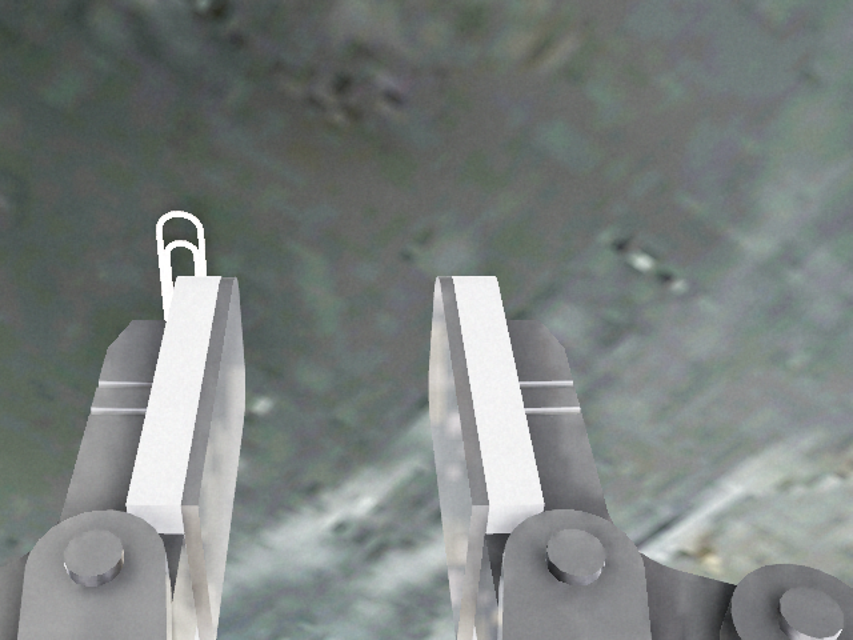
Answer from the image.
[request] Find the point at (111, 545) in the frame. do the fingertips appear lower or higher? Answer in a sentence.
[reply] In the frame, the fingertips appear higher than the point at (111, 545).
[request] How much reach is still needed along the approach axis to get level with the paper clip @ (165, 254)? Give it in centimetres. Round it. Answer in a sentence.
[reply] Only counting the approach direction, the paper clip @ (165, 254) is forward of the fingertip plane by 5 centimetres.
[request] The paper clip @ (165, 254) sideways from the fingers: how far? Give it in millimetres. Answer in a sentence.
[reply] The lateral shift required before the jaws line up with the paper clip @ (165, 254) is 29 millimetres left.
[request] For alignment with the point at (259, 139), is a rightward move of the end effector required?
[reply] No
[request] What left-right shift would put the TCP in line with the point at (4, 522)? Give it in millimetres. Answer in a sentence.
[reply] To line the gripper up with the point at (4, 522), it needs to move 69 millimetres left.
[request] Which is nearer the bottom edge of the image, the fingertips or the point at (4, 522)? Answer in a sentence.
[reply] The point at (4, 522) is nearer the bottom of the image than the fingertips.
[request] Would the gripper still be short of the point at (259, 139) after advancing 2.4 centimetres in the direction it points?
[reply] Yes
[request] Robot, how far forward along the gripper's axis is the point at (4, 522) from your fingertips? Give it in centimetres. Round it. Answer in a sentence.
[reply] The approach-axis offset between the TCP and the point at (4, 522) is 5 centimetres.
